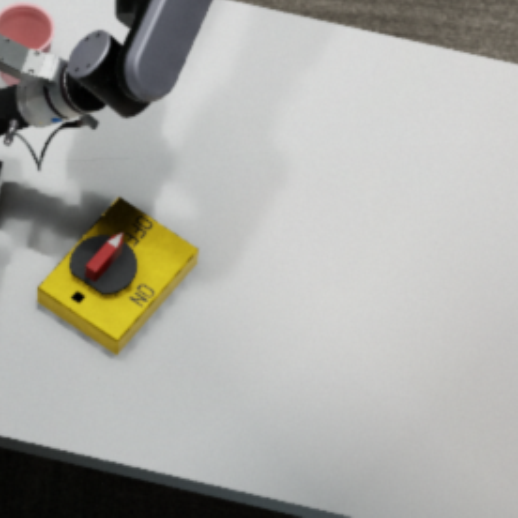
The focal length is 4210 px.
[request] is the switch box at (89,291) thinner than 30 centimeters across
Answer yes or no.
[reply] yes
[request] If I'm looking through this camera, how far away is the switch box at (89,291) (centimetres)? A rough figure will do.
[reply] 446
